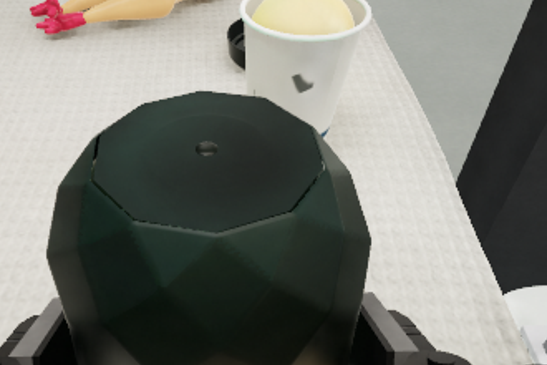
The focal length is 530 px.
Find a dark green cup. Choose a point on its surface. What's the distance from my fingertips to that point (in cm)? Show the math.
Where the fingertips would meet: at (212, 325), depth ≈ 15.1 cm
Dark green cup: at (143, 248), depth ≈ 9.2 cm
Ahead = object depth − fingertip depth = 9.2 − 15.1 = -5.9 cm
Right of the fingertips ≈ -1.3 cm
Down from the fingertips ≈ -2.3 cm
Distance = √(ahead² + right² + down²) = √((-5.9)² + (-1.3)² + (-2.3)²) = 6.5 cm
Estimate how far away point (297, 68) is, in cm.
29.2
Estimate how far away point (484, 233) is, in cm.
61.5
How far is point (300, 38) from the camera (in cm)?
27.5
